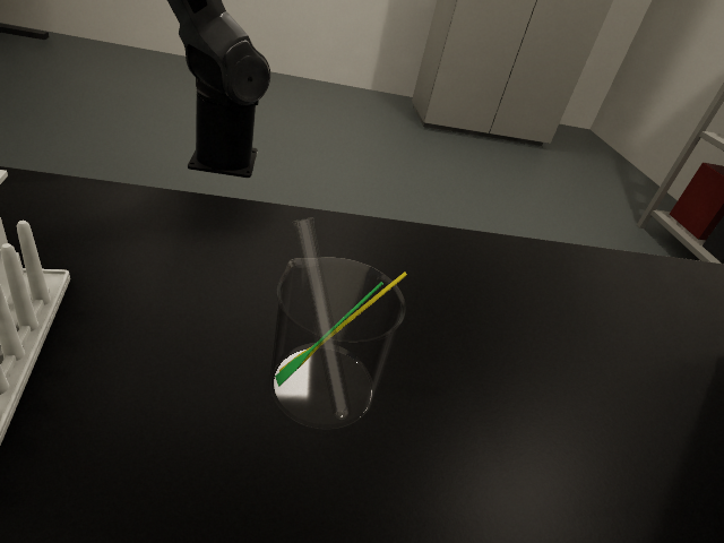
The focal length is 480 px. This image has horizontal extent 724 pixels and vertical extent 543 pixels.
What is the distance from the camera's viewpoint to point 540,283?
558 mm

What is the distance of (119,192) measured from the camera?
0.539m

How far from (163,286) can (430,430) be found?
10.25 inches

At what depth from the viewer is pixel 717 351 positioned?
518 millimetres

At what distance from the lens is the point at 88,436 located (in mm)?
308

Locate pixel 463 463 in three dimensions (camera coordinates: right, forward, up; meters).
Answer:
(0.072, 0.345, -0.137)

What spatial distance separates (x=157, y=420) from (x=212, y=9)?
425mm

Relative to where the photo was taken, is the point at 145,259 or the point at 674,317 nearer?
the point at 145,259

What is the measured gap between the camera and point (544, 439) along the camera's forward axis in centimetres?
37.7

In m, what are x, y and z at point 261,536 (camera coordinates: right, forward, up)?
(-0.058, 0.279, -0.153)

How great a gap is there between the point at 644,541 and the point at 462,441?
0.431 ft

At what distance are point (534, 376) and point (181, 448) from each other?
296 mm

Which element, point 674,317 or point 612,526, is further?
point 674,317

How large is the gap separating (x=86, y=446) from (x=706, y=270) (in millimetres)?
751

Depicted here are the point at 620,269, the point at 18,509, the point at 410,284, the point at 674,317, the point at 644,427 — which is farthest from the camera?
the point at 620,269

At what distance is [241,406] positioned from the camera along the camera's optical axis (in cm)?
34.7

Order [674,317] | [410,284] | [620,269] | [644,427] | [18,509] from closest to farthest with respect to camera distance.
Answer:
1. [18,509]
2. [644,427]
3. [410,284]
4. [674,317]
5. [620,269]

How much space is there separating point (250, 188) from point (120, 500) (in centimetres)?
188.8

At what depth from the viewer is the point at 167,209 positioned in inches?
20.91

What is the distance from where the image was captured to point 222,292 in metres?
0.440

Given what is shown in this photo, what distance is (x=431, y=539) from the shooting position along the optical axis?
11.71 inches

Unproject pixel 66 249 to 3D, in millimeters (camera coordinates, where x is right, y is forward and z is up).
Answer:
(-272, 446, 20)

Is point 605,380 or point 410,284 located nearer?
point 605,380
